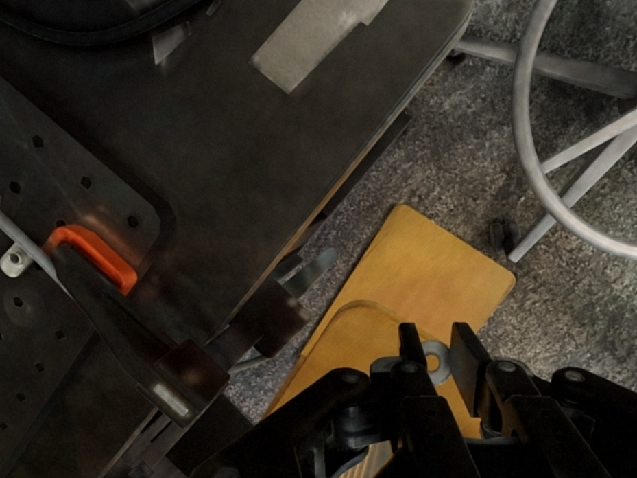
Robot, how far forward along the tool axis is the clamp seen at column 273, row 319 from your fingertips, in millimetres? 76 millimetres.
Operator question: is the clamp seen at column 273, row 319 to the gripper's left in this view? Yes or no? Yes.
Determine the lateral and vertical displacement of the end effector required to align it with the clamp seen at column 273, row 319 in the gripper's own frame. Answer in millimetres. Left: 83 millimetres, down: 19 millimetres.
